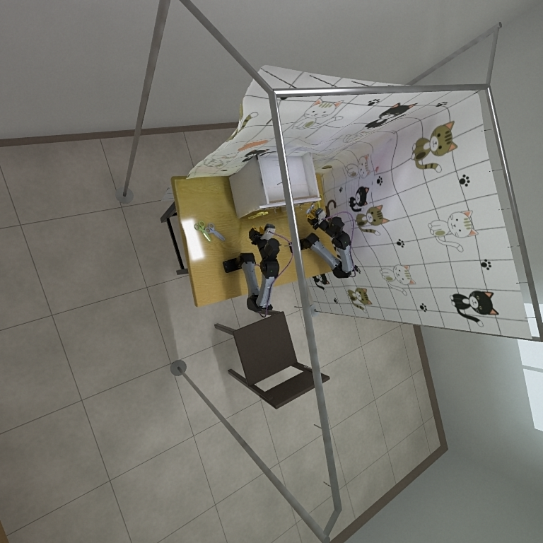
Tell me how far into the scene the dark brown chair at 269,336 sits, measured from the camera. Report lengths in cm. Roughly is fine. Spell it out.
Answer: Two hundred twenty-eight centimetres.
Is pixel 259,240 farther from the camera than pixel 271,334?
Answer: No.
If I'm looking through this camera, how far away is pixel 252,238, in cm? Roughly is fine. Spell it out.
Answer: One hundred fifty-six centimetres.
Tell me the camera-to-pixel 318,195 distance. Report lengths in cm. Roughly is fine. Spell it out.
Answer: One hundred sixty-eight centimetres.
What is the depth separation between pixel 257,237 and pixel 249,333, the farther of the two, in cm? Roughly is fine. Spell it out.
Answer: Sixty-seven centimetres.
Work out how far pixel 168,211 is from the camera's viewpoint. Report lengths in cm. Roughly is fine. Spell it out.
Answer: Two hundred eight centimetres.
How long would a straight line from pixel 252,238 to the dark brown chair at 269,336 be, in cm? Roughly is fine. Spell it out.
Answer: Ninety-six centimetres.
